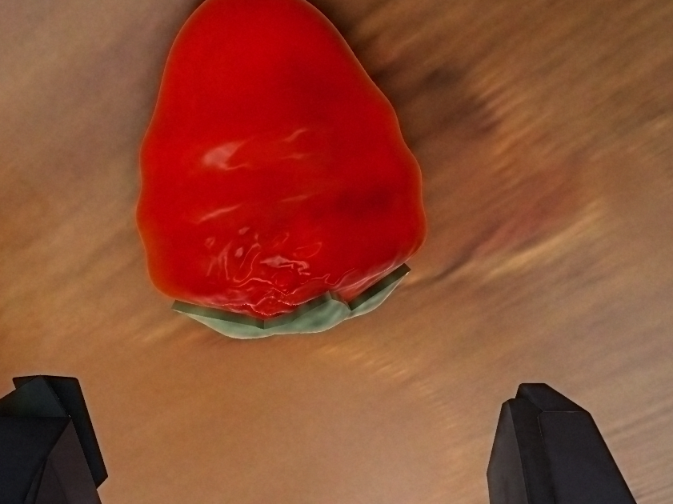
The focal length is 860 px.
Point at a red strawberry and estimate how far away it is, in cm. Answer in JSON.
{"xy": [280, 238], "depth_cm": 10.1}
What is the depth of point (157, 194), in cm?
10.7
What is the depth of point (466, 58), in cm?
13.0
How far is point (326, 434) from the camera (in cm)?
19.8
